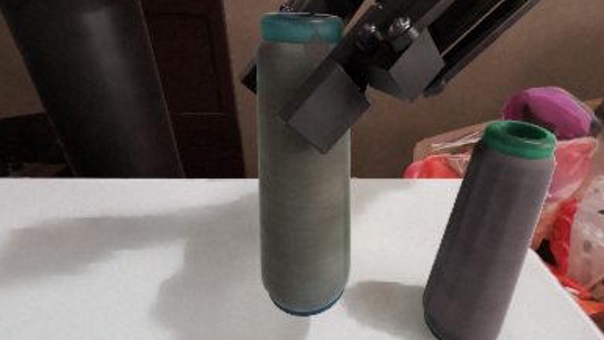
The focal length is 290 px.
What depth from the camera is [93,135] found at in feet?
1.307

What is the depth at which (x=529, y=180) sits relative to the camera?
0.086 meters

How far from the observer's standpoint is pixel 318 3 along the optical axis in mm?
94

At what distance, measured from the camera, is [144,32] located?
1.316 feet

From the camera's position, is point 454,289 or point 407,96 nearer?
point 407,96

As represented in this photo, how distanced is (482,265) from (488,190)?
0.107 feet

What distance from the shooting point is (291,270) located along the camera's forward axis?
10.6cm

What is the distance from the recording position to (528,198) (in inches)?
3.51

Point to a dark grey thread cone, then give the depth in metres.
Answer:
(523, 151), 0.085 metres

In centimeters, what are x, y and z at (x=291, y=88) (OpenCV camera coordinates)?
(-0.1, -2.1, 7.7)

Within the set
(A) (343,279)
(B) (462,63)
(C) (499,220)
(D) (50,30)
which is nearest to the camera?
(B) (462,63)

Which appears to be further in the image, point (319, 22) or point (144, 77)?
point (144, 77)

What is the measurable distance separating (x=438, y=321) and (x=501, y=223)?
63 mm

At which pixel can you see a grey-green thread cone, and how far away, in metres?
(310, 276), 0.107 metres

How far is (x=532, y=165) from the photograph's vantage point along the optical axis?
85 mm

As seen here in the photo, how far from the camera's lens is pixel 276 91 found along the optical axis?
0.259 feet

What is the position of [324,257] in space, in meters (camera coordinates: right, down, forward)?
(0.010, 0.031, 0.104)

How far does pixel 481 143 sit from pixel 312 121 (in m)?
0.070

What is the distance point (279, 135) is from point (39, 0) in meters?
0.380
